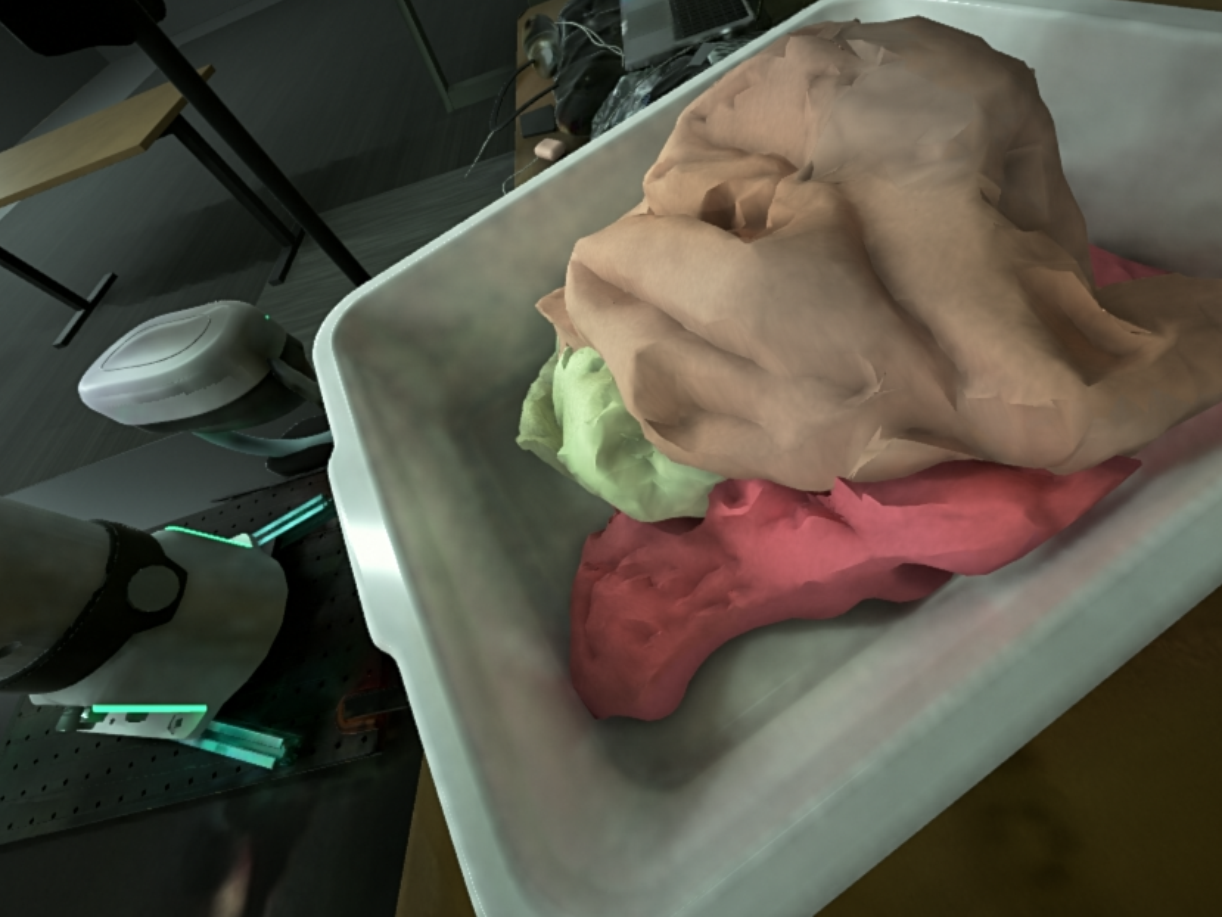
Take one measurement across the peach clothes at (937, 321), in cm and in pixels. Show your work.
Real size ≈ 16.4 cm
Endpoints: (667, 141), (1137, 454)
Apparent size = √((1137 - 667)² + (454 - 141)²) = 565 px
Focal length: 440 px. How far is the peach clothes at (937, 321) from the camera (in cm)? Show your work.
Depth = focal length · real size / apparent size = 440 · 16.4 / 565 = 12.8 cm
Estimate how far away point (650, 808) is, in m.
0.14
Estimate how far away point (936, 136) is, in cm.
11.1
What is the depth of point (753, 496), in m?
0.16
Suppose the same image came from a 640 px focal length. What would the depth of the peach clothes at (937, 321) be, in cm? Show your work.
Depth = focal length · real size / apparent size = 640 · 16.4 / 565 = 18.6 cm
